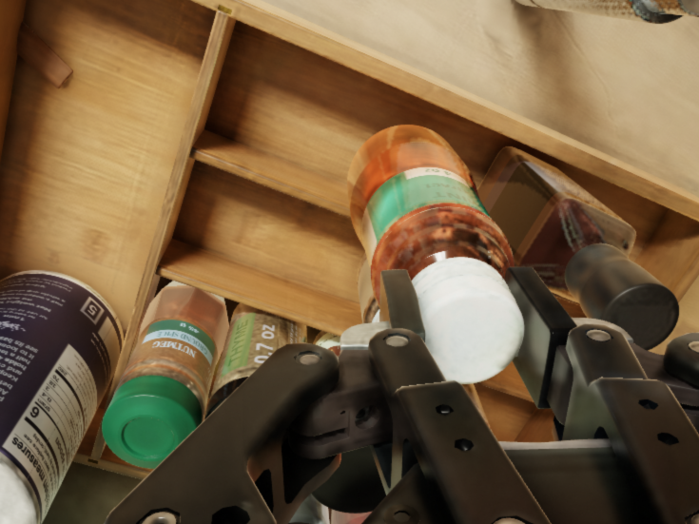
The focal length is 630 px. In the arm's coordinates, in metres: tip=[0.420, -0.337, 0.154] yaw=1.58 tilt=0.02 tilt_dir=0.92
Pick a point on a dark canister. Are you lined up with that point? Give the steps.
Dark canister: at (21, 376)
Where the gripper would land: (398, 176)
Offset right in the image ≈ -0.170 m
Offset up in the image ≈ -0.074 m
Image right, in the arm's axes = (cos(yaw), sin(yaw)) = (cos(1.58), sin(1.58)) = (-0.009, 1.000)
Image up, in the arm's axes = (-sin(yaw), cos(yaw)) = (-1.000, -0.009)
Move = offset right × image right + offset up × image up = -0.170 × (-0.009, 1.000) + (-0.074) × (-1.000, -0.009) = (0.076, -0.169) m
New position = tip + move = (0.420, -0.337) + (0.076, -0.169) = (0.496, -0.506) m
Length of the move = √(0.076² + (-0.169)²) = 0.185 m
Lined up (within 0.02 m)? 0.185 ≥ 0.02, so no
